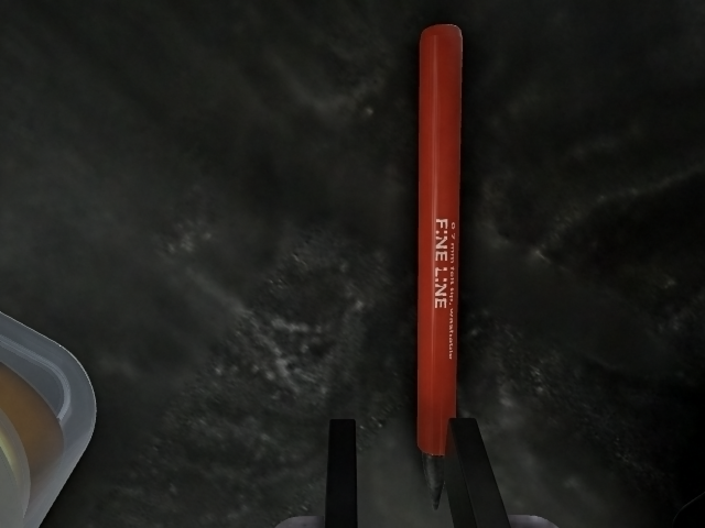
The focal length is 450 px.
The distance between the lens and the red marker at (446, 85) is 125 mm.
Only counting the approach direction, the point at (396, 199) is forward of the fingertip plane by 42 mm.
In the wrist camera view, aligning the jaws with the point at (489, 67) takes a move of 28 mm right and 96 mm up.
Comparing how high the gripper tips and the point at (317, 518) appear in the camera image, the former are higher.
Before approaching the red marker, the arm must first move 13 mm right and 92 mm up.
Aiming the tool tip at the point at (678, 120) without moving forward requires 88 mm right and 81 mm up.
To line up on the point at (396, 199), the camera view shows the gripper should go up.
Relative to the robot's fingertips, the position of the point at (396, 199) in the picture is higher.
